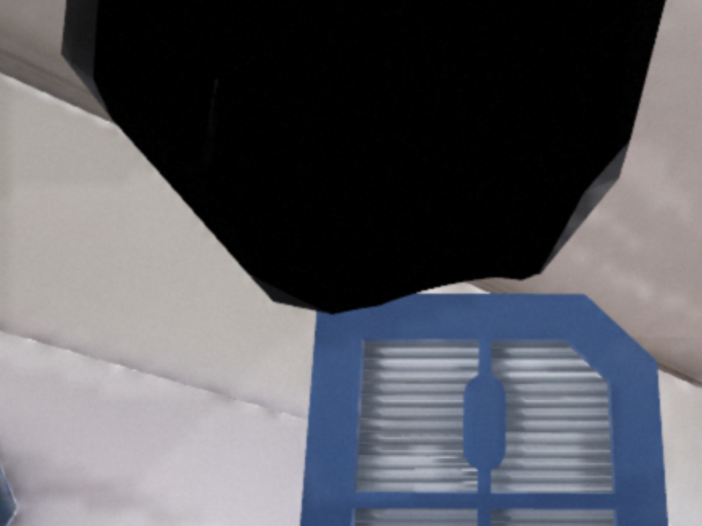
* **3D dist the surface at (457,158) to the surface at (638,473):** 11.8cm
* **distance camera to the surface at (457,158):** 2.2cm
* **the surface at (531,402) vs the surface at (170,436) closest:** The surface at (531,402)
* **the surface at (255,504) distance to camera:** 23.7cm
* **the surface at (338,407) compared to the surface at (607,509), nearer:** The surface at (607,509)
